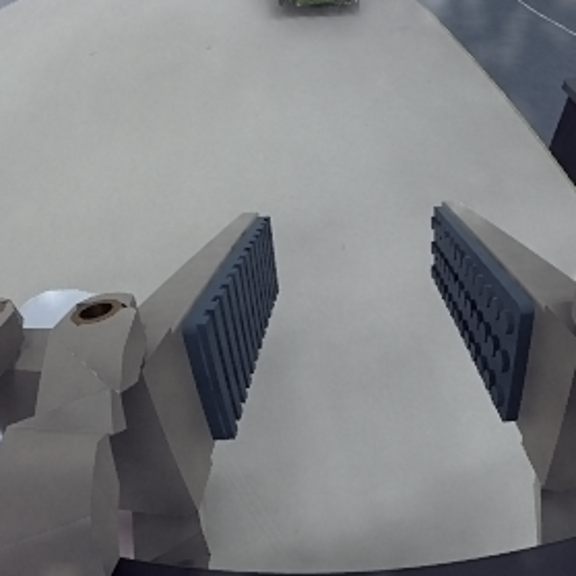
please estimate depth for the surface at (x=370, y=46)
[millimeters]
241 mm.
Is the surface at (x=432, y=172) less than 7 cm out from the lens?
No.
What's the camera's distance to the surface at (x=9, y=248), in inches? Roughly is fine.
8 in.
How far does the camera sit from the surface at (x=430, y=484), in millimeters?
118 mm.
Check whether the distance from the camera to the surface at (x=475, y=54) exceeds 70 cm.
Yes.
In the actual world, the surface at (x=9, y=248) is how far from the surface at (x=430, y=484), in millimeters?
215 mm.
